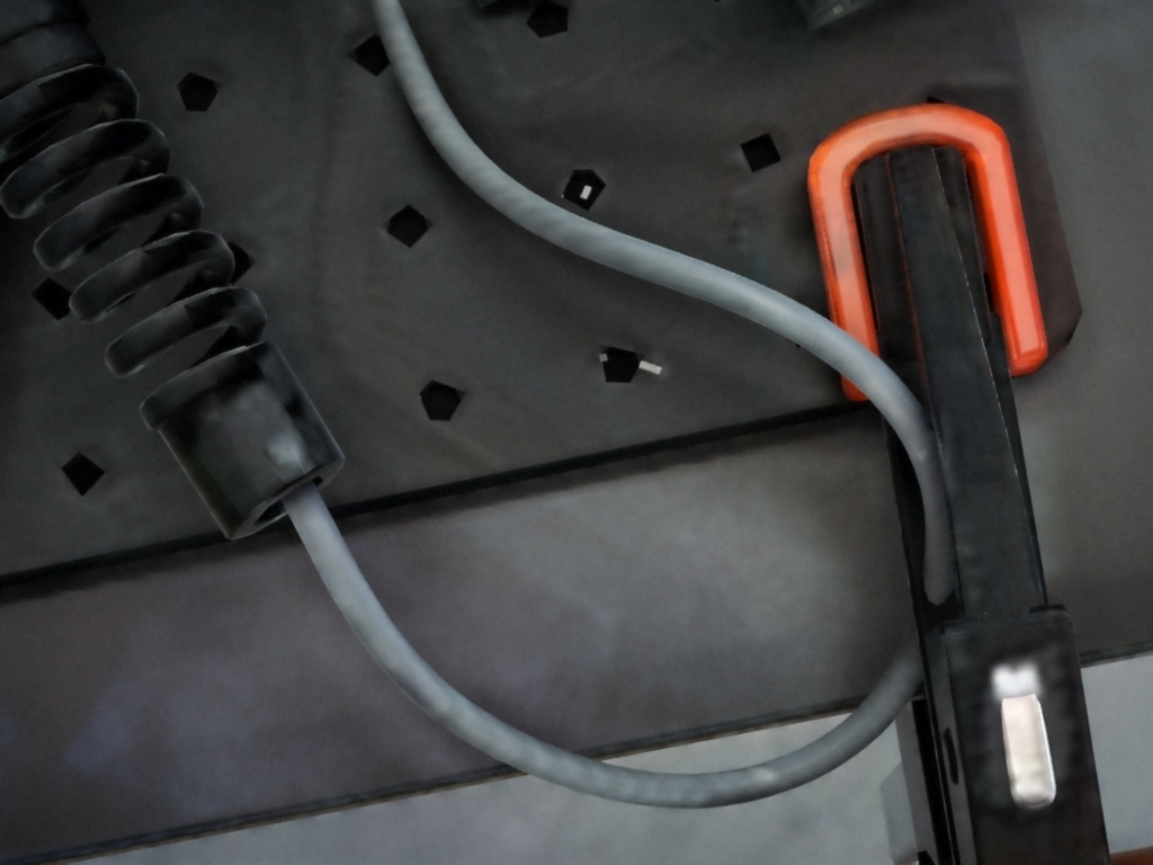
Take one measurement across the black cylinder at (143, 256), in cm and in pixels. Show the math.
Physical size ≈ 2.1 cm
Opposite edges: (68, 303), (200, 222)
Apparent size = √((200 - 68)² + (303 - 222)²) = 155 px
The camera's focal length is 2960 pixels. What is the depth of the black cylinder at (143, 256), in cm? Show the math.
Depth = focal length · physical size / apparent size = 2960 · 2.1 / 155 = 40.1 cm
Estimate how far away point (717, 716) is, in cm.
41.4
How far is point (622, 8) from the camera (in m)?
0.417
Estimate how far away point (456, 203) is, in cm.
41.3
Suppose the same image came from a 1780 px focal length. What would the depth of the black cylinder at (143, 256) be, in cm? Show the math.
Depth = focal length · physical size / apparent size = 1780 · 2.1 / 155 = 24.1 cm
